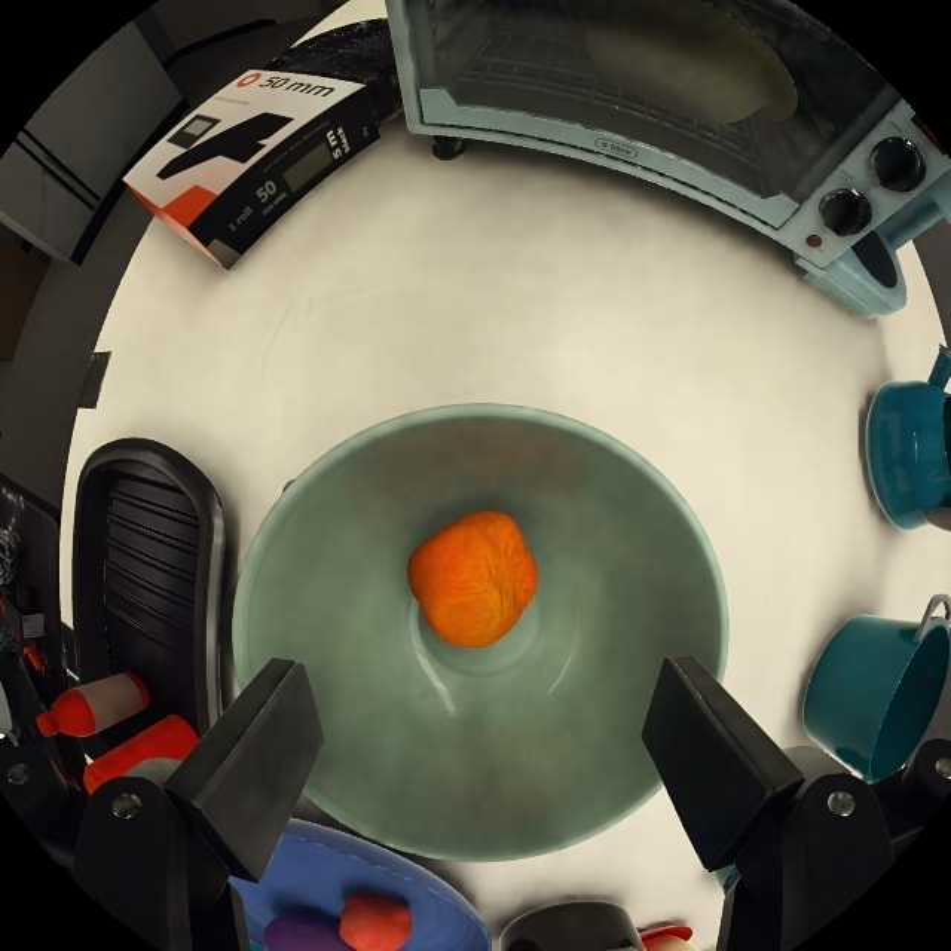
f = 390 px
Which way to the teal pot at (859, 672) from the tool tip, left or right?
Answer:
right
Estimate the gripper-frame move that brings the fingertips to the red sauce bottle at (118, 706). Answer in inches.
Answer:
9.3 to the left / 4.5 down / 2.7 forward
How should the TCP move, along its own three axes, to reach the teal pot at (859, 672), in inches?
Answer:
9.5 to the right / 3.3 down / 2.4 forward
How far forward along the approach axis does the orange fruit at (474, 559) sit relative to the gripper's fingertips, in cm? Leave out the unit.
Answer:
6.9
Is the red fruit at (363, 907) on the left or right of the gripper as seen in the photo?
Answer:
left
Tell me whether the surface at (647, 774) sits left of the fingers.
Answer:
no
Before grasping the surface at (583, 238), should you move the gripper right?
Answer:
yes
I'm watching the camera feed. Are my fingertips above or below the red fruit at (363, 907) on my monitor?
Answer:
above
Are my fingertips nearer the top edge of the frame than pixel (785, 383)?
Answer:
no
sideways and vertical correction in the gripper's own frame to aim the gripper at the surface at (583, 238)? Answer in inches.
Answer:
2.7 to the right / 7.2 up
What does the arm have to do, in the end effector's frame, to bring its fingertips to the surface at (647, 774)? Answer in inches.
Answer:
2.5 to the right / 2.7 down / 1.1 forward
